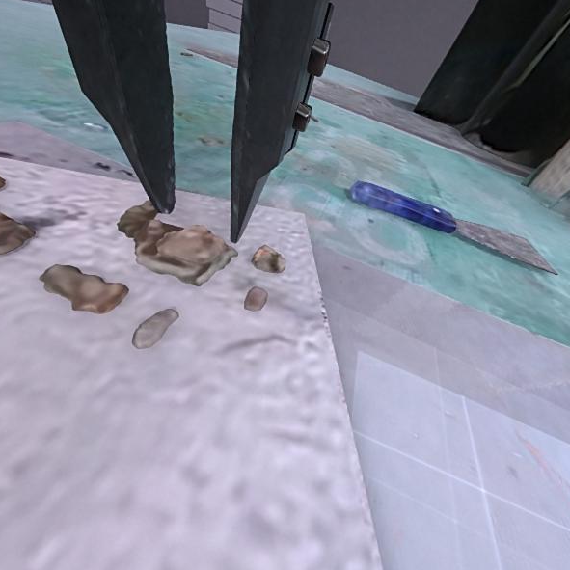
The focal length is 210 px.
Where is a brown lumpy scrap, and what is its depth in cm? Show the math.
Pixel: (67, 281)
Endpoints: (39, 276), (118, 303)
Span in pixels = √((118 − 39)² + (303 − 276)²) = 83 px
Actual span ≈ 3.2 cm
Distance = focal length × actual span / span in pixels = 210 × 3.2 / 83 = 8.1 cm
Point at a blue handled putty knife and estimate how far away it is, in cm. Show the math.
Pixel: (443, 225)
Endpoints: (350, 187), (543, 257)
Span in pixels = √((543 − 350)² + (257 − 187)²) = 205 px
Actual span ≈ 21.9 cm
Distance = focal length × actual span / span in pixels = 210 × 21.9 / 205 = 22.4 cm
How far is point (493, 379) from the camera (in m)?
0.114
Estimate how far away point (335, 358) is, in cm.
9.2
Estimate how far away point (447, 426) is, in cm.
9.3
